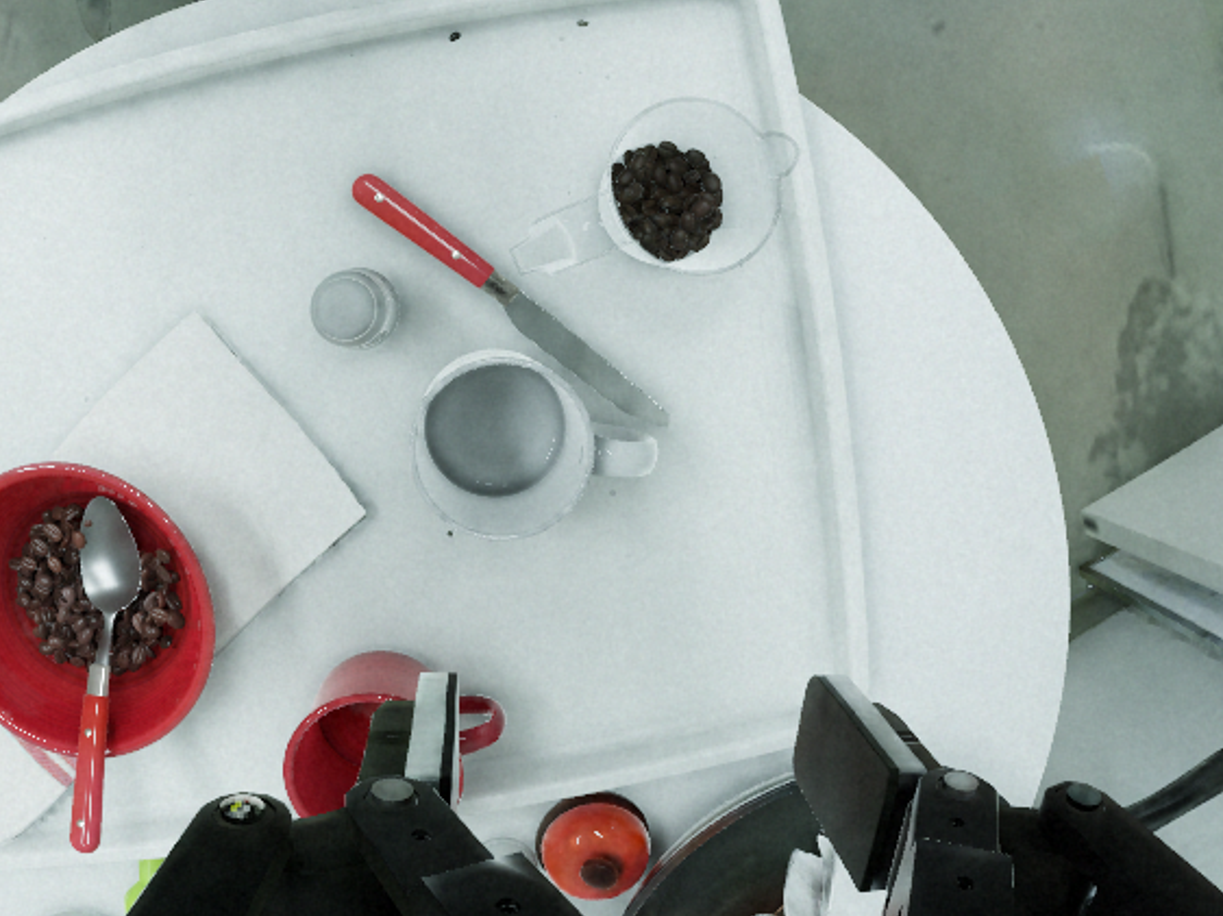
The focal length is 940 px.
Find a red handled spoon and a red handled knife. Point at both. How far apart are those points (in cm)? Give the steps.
Red handled spoon: pixel (120, 564), depth ≈ 49.8 cm
Red handled knife: pixel (534, 314), depth ≈ 48.8 cm
Gap across the image ≈ 26.3 cm
Depth gap = 49.8 - 48.8 = 1.0 cm
Distance = √(gap across the image² + depth gap²) = √(26.3² + 1.0²) = 26.3 cm
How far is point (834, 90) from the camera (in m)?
1.153
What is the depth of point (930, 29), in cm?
113.4
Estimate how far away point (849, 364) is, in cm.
50.7
